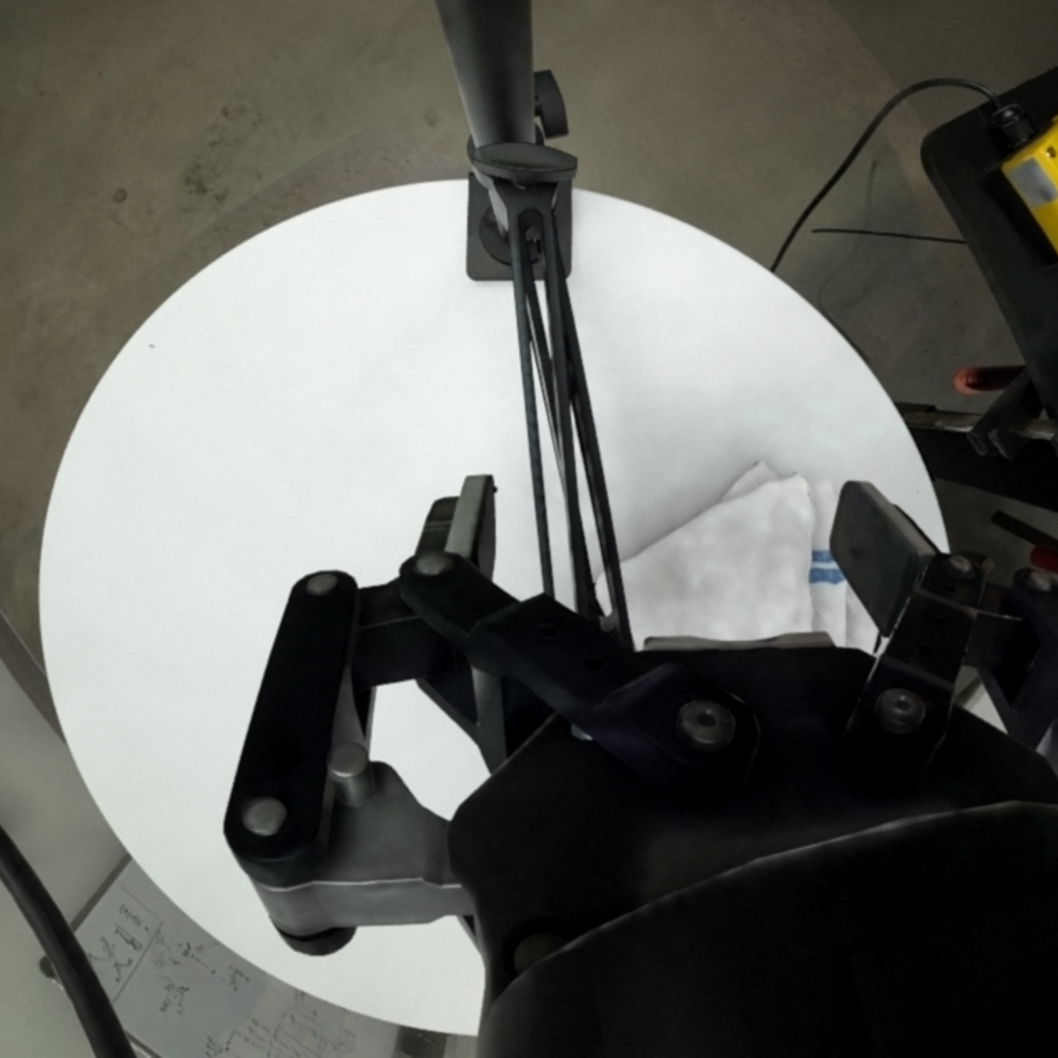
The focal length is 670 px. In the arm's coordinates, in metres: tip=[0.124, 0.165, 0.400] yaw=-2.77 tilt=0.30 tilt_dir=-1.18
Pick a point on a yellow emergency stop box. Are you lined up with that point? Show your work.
Yellow emergency stop box: at (1051, 233)
Going straight down, the gripper lands at: (585, 418)
Error right in the picture ≈ 0.277 m
Error up in the picture ≈ 0.141 m
Picture right, in the arm's axes = (cos(yaw), sin(yaw)) = (cos(-2.77), sin(-2.77)) = (-0.932, -0.363)
Picture up, in the arm's axes = (-sin(yaw), cos(yaw)) = (0.363, -0.932)
Move = error right × picture right + error up × picture up = 0.277 × (-0.932, -0.363) + 0.141 × (0.363, -0.932) = (-0.207, -0.232) m
New position = tip + move = (0.124, 0.165) + (-0.207, -0.232) = (-0.083, -0.067) m
Distance to move = √((-0.207)² + (-0.232)²) = 0.311 m
Lined up (within 0.02 m)? 0.311 ≥ 0.02, so no
